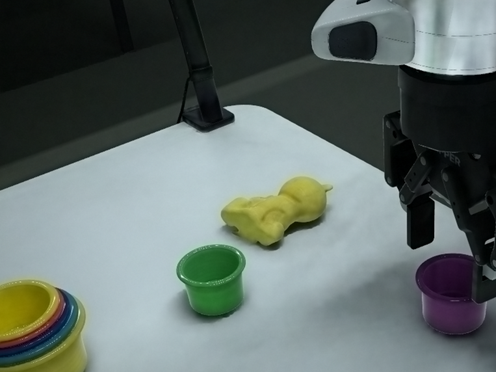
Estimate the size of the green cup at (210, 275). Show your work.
Physical span ~ 5.9 cm
Edges: (210, 245), (210, 315)
Span in pixels = 315 - 245 = 70 px
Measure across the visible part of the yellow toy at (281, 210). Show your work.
Physical span ~ 8.7 cm
Edges: (236, 227), (326, 195)
Span in pixels = sqrt((326 - 236)**2 + (227 - 195)**2) = 96 px
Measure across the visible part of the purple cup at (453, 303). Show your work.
Physical span ~ 6.3 cm
Edges: (443, 254), (460, 334)
Span in pixels = sqrt((460 - 443)**2 + (334 - 254)**2) = 82 px
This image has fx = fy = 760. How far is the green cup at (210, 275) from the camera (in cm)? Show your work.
Distance = focal length * physical span / span in pixels = 760 * 5.9 / 70 = 64.1 cm
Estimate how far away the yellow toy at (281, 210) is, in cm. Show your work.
Distance = focal length * physical span / span in pixels = 760 * 8.7 / 96 = 68.9 cm
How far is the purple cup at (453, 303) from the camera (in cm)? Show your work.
Distance = focal length * physical span / span in pixels = 760 * 6.3 / 82 = 58.4 cm
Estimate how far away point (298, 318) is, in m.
0.602
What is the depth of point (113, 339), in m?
0.595
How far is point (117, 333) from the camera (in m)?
0.601
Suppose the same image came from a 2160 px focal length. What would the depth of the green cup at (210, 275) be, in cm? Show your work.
Distance = focal length * physical span / span in pixels = 2160 * 5.9 / 70 = 182.1 cm
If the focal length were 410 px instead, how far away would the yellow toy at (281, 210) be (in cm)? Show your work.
Distance = focal length * physical span / span in pixels = 410 * 8.7 / 96 = 37.2 cm
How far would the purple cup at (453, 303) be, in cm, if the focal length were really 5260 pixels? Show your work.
Distance = focal length * physical span / span in pixels = 5260 * 6.3 / 82 = 404.1 cm
